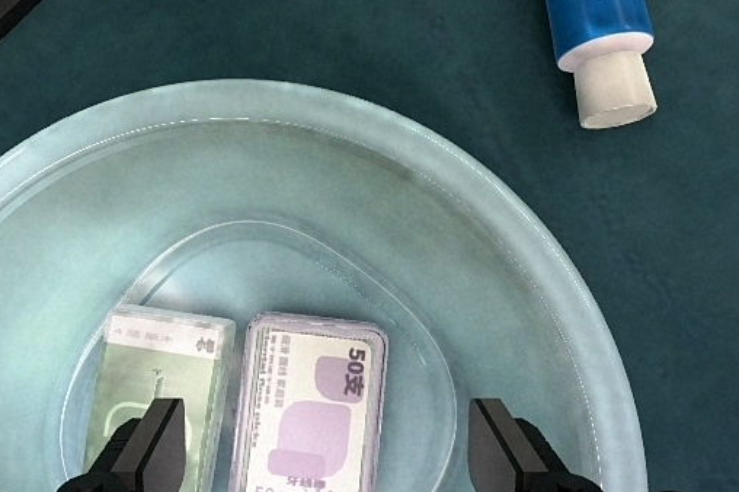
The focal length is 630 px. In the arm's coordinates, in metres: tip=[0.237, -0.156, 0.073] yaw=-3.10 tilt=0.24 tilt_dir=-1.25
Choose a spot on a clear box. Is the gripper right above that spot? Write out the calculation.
Clear box: pixel (309, 392)
Going straight down, the gripper lands at: (338, 373)
Gap right in the picture ≈ -0.011 m
Gap up in the picture ≈ -0.008 m
Picture right, in the arm's axes = (cos(yaw), sin(yaw)) = (cos(-3.10), sin(-3.10)) = (-0.999, -0.042)
Picture up, in the arm's axes = (-sin(yaw), cos(yaw)) = (0.042, -0.999)
Move = gap right · picture right + gap up · picture up = -0.011 · (-0.999, -0.042) + (-0.008) · (0.042, -0.999) = (0.011, 0.008) m
Goal = tip + move = (0.237, -0.156) + (0.011, 0.008) = (0.248, -0.148) m
Length of the move = √(0.011² + 0.008²) = 0.014 m
Lined up (within 0.02 m)? 0.014 < 0.02, so yes
